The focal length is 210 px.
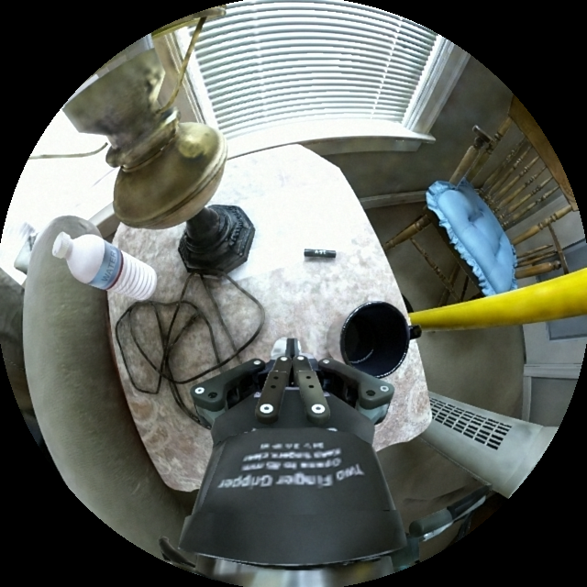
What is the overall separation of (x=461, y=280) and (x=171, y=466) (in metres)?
1.409

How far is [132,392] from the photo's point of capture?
26.4 centimetres

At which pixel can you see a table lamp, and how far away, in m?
(172, 158), 0.118 m

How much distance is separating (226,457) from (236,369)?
3.24 inches

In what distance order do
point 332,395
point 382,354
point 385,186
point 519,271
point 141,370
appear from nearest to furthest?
point 332,395 → point 382,354 → point 141,370 → point 519,271 → point 385,186

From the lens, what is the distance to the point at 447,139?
0.487 m

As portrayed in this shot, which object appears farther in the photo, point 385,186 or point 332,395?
point 385,186

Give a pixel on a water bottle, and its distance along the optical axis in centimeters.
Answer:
[114,271], 19.6 centimeters

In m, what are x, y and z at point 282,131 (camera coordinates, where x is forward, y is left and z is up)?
(0.433, 0.031, 0.437)

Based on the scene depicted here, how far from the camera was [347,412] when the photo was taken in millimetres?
93

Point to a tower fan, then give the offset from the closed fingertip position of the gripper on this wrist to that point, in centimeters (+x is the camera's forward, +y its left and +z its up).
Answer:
(455,426), offset (12.5, -40.1, -27.8)

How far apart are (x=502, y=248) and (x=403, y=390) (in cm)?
67.7

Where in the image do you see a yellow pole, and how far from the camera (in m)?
(464,315), 0.329 m

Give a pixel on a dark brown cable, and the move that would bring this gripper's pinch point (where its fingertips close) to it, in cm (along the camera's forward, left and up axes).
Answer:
(164, 358), offset (7.1, 19.9, -4.8)

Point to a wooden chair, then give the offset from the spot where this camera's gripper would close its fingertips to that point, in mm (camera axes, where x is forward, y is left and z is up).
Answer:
(473, 152), offset (129, -517, 455)

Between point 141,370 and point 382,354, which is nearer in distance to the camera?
point 382,354

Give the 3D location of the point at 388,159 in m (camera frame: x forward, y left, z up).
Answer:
(0.604, -0.361, 0.510)

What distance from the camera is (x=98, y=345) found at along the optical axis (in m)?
0.248

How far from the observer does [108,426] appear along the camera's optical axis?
191mm

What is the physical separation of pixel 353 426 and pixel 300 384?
0.129ft

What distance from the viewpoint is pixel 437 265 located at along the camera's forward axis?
0.904 meters

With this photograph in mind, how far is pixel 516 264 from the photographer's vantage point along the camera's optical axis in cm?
44.0

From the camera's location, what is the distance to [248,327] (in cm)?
29.2
